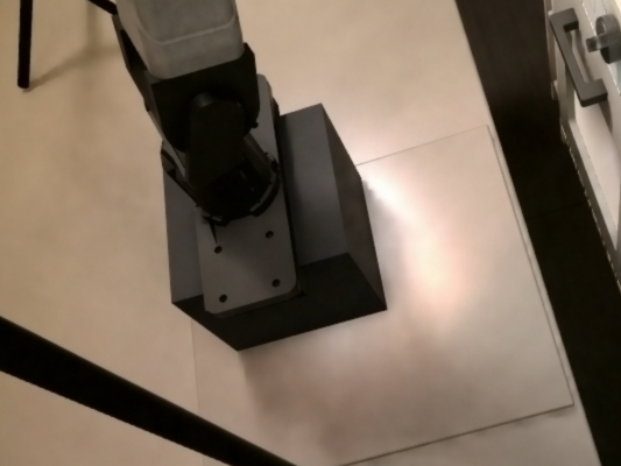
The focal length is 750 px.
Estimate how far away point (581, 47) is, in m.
0.81
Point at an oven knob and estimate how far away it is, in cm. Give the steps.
Location: (608, 34)
Opposite edges: (598, 17), (610, 63)
Size in pixels = √((610 − 598)² + (63 − 17)²) = 48 px
Actual size ≈ 3.9 cm
Distance from the camera = focal length × actual size / size in pixels = 750 × 3.9 / 48 = 60.9 cm
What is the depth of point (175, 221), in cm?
58.7
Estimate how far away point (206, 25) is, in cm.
41.0
